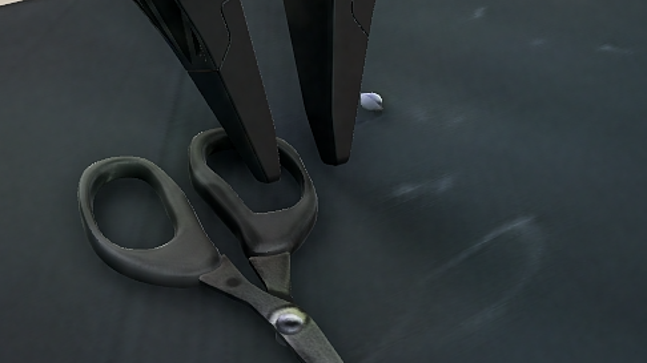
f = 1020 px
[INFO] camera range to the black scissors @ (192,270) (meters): 0.245
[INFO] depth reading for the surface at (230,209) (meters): 0.263
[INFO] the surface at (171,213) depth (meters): 0.262
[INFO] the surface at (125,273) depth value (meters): 0.247
